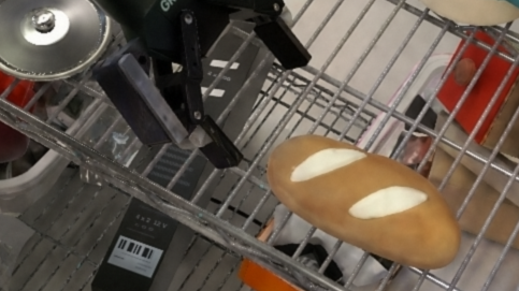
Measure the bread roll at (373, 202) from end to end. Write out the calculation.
Real size ~ 13.8 cm
Endpoints: (268, 159), (460, 238)
Size in the image = sqrt((460 - 268)**2 + (238 - 159)**2) = 208 px
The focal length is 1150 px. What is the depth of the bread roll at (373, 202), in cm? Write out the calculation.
Distance = focal length * real size / size in the image = 1150 * 13.8 / 208 = 76.3 cm
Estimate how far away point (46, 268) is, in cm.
153.0
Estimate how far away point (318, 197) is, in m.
0.748
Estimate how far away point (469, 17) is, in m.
0.872
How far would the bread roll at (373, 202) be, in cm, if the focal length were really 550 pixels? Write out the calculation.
Distance = focal length * real size / size in the image = 550 * 13.8 / 208 = 36.5 cm
